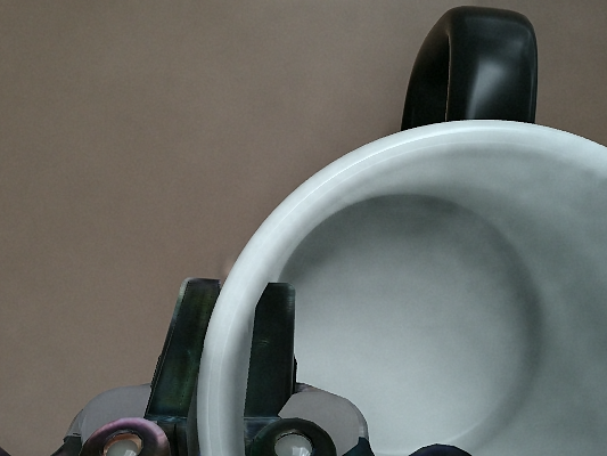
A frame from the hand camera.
Question: Find the depth of the point at 17,388.
Answer: 204 mm

Question: Along the viewing direction, how far away is the point at 419,339?
Answer: 182 mm

Question: Depth estimate for the point at 571,374, please.
Answer: 157 mm

